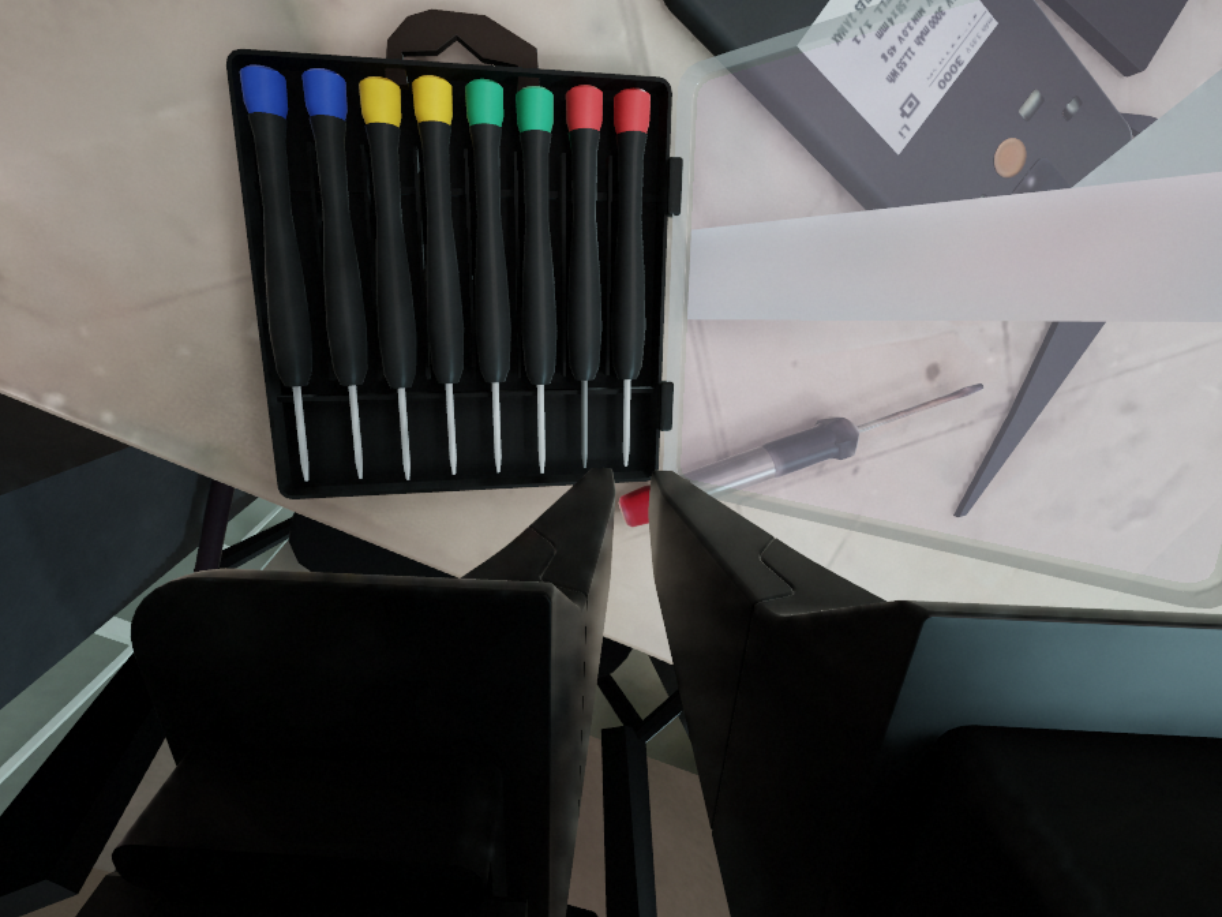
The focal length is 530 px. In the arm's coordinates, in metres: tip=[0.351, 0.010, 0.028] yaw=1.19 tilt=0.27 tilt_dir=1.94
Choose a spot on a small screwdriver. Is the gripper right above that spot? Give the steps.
Small screwdriver: at (535, 354)
Where the gripper would land: (572, 425)
Gap right in the picture ≈ -0.014 m
Gap up in the picture ≈ 0.024 m
Picture right, in the arm's axes = (cos(yaw), sin(yaw)) = (cos(1.19), sin(1.19)) = (0.372, 0.928)
Picture up, in the arm's axes = (-sin(yaw), cos(yaw)) = (-0.928, 0.372)
Move = gap right × picture right + gap up × picture up = -0.014 × (0.372, 0.928) + 0.024 × (-0.928, 0.372) = (-0.027, -0.004) m
Target = tip + move = (0.351, 0.010) + (-0.027, -0.004) = (0.324, 0.006) m
Length of the move = √((-0.027)² + (-0.004)²) = 0.027 m
Lined up (within 0.02 m)? 0.027 ≥ 0.02, so no
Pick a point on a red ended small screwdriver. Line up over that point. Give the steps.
Red ended small screwdriver: at (630, 313)
Where the gripper would land: (572, 425)
Gap right in the picture ≈ 0.014 m
Gap up in the picture ≈ 0.037 m
Picture right, in the arm's axes = (cos(yaw), sin(yaw)) = (cos(1.19), sin(1.19)) = (0.372, 0.928)
Picture up, in the arm's axes = (-sin(yaw), cos(yaw)) = (-0.928, 0.372)
Move = gap right × picture right + gap up × picture up = 0.014 × (0.372, 0.928) + 0.037 × (-0.928, 0.372) = (-0.029, 0.027) m
Target = tip + move = (0.351, 0.010) + (-0.029, 0.027) = (0.322, 0.037) m
Length of the move = √((-0.029)² + 0.027²) = 0.040 m
Lined up already (within 0.02 m)? 0.040 ≥ 0.02, so no
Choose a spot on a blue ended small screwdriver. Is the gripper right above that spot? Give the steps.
Blue ended small screwdriver: at (348, 300)
Where the gripper would land: (572, 425)
Gap right in the picture ≈ -0.067 m
Gap up in the picture ≈ 0.038 m
Picture right, in the arm's axes = (cos(yaw), sin(yaw)) = (cos(1.19), sin(1.19)) = (0.372, 0.928)
Picture up, in the arm's axes = (-sin(yaw), cos(yaw)) = (-0.928, 0.372)
Move = gap right × picture right + gap up × picture up = -0.067 × (0.372, 0.928) + 0.038 × (-0.928, 0.372) = (-0.060, -0.048) m
Target = tip + move = (0.351, 0.010) + (-0.060, -0.048) = (0.291, -0.038) m
Length of the move = √((-0.060)² + (-0.048)²) = 0.077 m
Lined up (within 0.02 m)? 0.077 ≥ 0.02, so no
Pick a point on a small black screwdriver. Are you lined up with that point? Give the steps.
Small black screwdriver: at (583, 124)
Where the gripper would land: (572, 425)
Gap right in the picture ≈ -0.002 m
Gap up in the picture ≈ 0.088 m
Picture right, in the arm's axes = (cos(yaw), sin(yaw)) = (cos(1.19), sin(1.19)) = (0.372, 0.928)
Picture up, in the arm's axes = (-sin(yaw), cos(yaw)) = (-0.928, 0.372)
Move = gap right × picture right + gap up × picture up = -0.002 × (0.372, 0.928) + 0.088 × (-0.928, 0.372) = (-0.082, 0.031) m
Target = tip + move = (0.351, 0.010) + (-0.082, 0.031) = (0.269, 0.041) m
Length of the move = √((-0.082)² + 0.031²) = 0.088 m
Lined up (within 0.02 m)? 0.088 ≥ 0.02, so no
